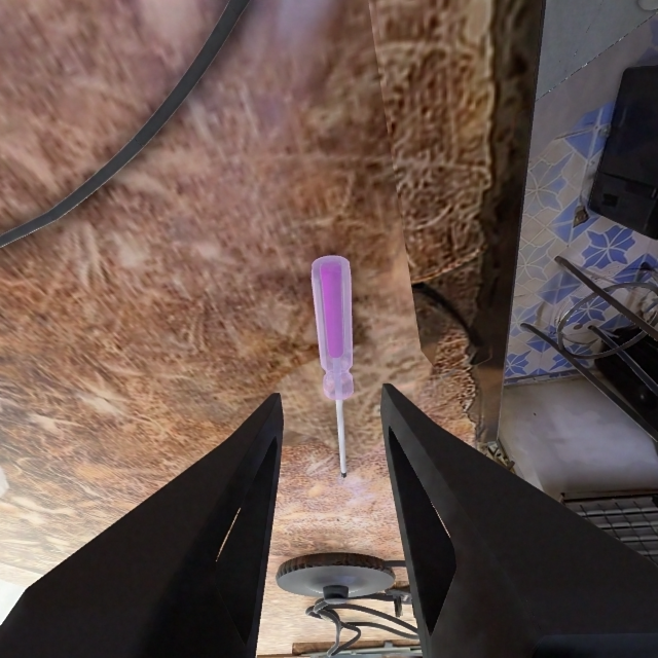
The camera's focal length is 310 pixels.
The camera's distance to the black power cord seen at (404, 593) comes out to 44 cm.
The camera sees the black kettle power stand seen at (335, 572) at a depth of 37 cm.
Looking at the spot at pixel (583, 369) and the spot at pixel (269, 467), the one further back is the spot at pixel (583, 369).
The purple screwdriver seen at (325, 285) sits 12 cm from the camera.
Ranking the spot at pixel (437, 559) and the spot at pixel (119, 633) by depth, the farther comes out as the spot at pixel (437, 559).
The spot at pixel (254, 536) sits 9 cm from the camera.
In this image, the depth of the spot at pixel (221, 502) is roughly 6 cm.
